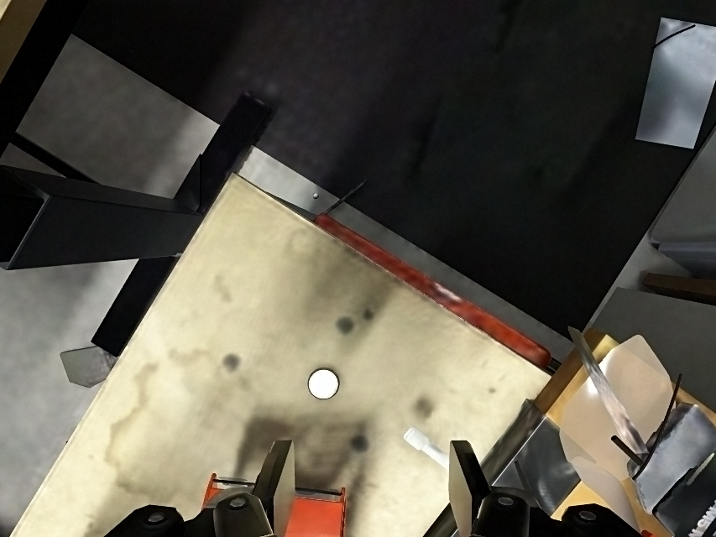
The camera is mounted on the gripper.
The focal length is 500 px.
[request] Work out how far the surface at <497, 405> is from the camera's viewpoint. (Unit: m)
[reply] 0.243
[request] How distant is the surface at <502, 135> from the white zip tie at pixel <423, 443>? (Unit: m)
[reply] 1.059
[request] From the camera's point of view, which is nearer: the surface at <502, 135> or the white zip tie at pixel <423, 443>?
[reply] white zip tie at pixel <423, 443>
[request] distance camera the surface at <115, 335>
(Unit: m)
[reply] 1.086
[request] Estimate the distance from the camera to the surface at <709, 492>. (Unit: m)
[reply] 0.196
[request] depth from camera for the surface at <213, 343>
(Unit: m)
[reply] 0.244
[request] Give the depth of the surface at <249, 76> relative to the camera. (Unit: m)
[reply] 1.147
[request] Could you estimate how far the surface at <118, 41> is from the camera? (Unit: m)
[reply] 1.139
